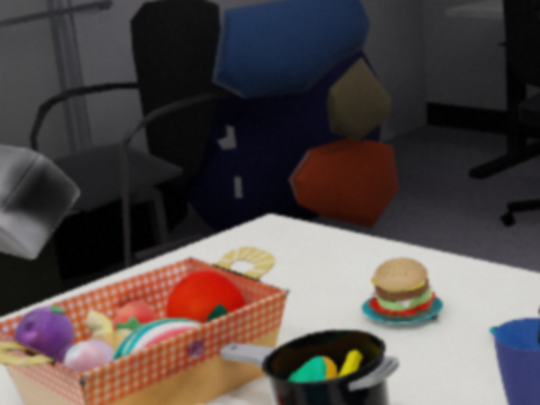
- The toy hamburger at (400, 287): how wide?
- 0.08 meters
